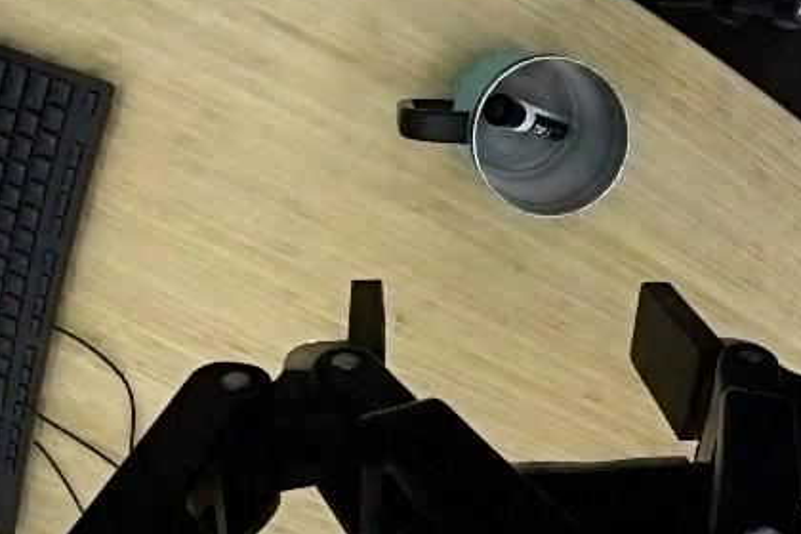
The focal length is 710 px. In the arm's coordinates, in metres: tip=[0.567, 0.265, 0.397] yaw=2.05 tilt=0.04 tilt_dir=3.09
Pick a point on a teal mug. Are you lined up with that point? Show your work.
Teal mug: pixel (502, 157)
Spot straight below the gripper: (416, 124)
Offset right in the picture ≈ 0.058 m
Offset up in the picture ≈ -0.020 m
Picture right, in the arm's axes = (cos(yaw), sin(yaw)) = (cos(2.05), sin(2.05)) = (-0.461, 0.887)
Picture up, in the arm's axes = (-sin(yaw), cos(yaw)) = (-0.887, -0.461)
Move = offset right · picture right + offset up · picture up = 0.058 · (-0.461, 0.887) + (-0.020) · (-0.887, -0.461) = (-0.009, 0.061) m
Target = tip + move = (0.567, 0.265) + (-0.009, 0.061) = (0.558, 0.326) m
Distance to move = √((-0.009)² + 0.061²) = 0.062 m
Lined up (within 0.02 m)? 0.062 ≥ 0.02, so no
